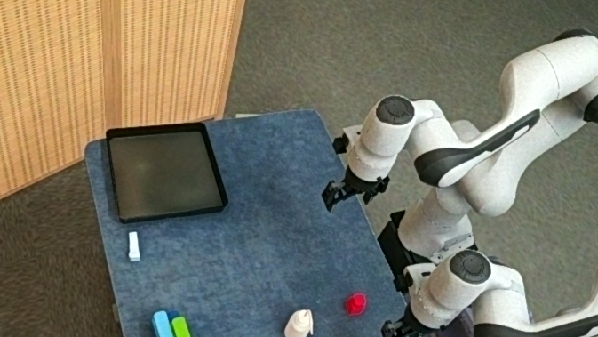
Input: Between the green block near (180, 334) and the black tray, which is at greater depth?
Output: The black tray is deeper.
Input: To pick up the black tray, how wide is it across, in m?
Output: About 0.29m.
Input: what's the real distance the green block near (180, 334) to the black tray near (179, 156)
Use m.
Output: I get 0.56m.
